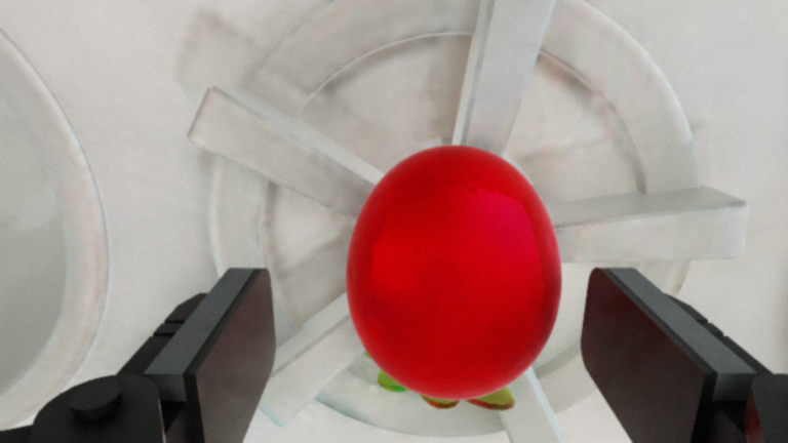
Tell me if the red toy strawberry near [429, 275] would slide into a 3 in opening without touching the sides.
Yes
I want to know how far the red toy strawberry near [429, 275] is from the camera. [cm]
Maybe 9.1 cm.
